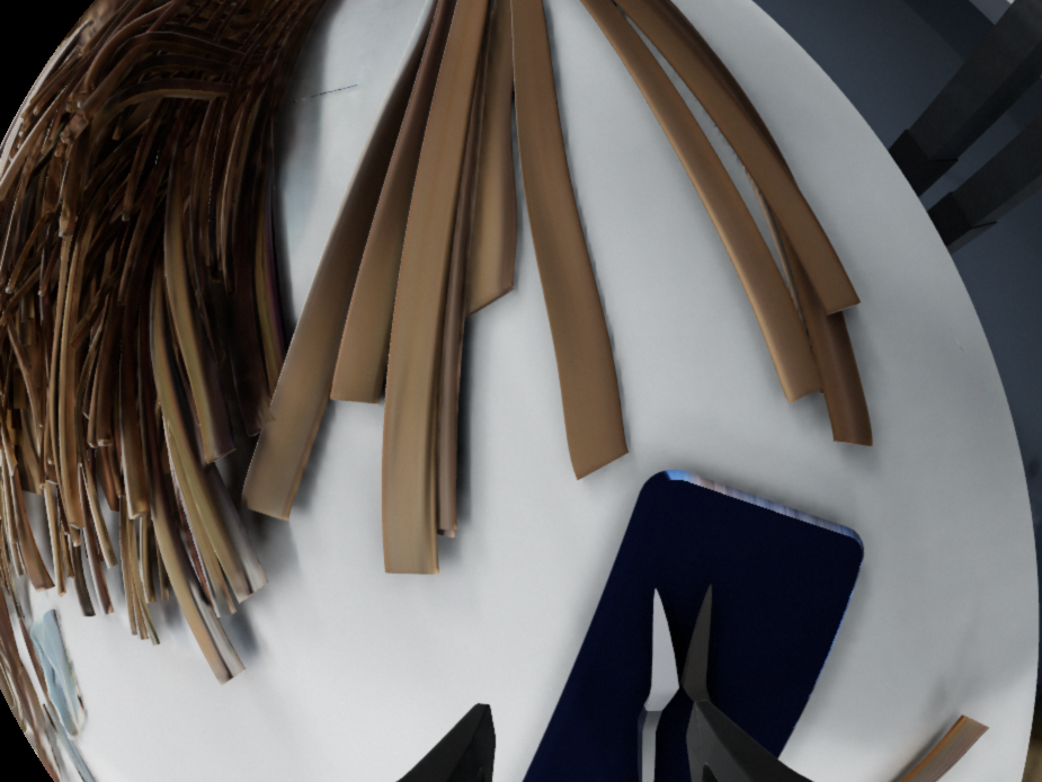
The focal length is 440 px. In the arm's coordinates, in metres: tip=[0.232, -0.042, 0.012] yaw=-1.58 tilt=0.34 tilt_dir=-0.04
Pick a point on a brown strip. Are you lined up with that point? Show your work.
Brown strip: at (589, 399)
Going straight down, the gripper lands at: (587, 669)
Error right in the image: about 0.001 m
Error up in the image: about 0.081 m
Image right, in the arm's axes = (cos(yaw), sin(yaw)) = (cos(-1.58), sin(-1.58)) = (-0.009, -1.000)
Image up, in the arm's axes = (-sin(yaw), cos(yaw)) = (1.000, -0.009)
Move = error right * image right + error up * image up = 0.001 * (-0.009, -1.000) + 0.081 * (1.000, -0.009) = (0.081, -0.002) m
Target = tip + move = (0.232, -0.042) + (0.081, -0.002) = (0.313, -0.044) m
Distance to move = sqrt(0.081^2 + (-0.002)^2) = 0.081 m
Lined up (within 0.02 m)? 0.081 >= 0.02, so no
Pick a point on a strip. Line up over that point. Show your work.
Strip: at (450, 340)
Going straight down, the gripper lands at: (587, 669)
Error right in the image: about -0.042 m
Error up in the image: about 0.099 m
Image right, in the arm's axes = (cos(yaw), sin(yaw)) = (cos(-1.58), sin(-1.58)) = (-0.009, -1.000)
Image up, in the arm's axes = (-sin(yaw), cos(yaw)) = (1.000, -0.009)
Move = error right * image right + error up * image up = -0.042 * (-0.009, -1.000) + 0.099 * (1.000, -0.009) = (0.099, 0.041) m
Target = tip + move = (0.232, -0.042) + (0.099, 0.041) = (0.331, -0.001) m
Distance to move = sqrt(0.099^2 + 0.041^2) = 0.107 m
Already lined up (within 0.02 m)? 0.107 >= 0.02, so no
